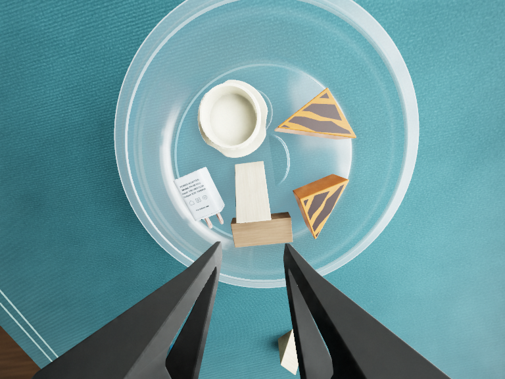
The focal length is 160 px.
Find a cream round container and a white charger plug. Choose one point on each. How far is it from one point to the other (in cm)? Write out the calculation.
Cream round container: pixel (235, 137), depth ≈ 13.7 cm
White charger plug: pixel (193, 191), depth ≈ 13.8 cm
Difference in the image plane ≈ 6.1 cm
Depth difference = 13.8 - 13.7 = 0.1 cm
Distance = √(difference in the image plane² + depth difference²) = √(6.1² + 0.1²) = 6.1 cm
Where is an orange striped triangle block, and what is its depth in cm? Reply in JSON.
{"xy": [323, 122], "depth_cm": 11.2}
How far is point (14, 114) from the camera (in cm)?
14.9
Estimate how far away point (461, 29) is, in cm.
12.1
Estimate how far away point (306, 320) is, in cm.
7.6
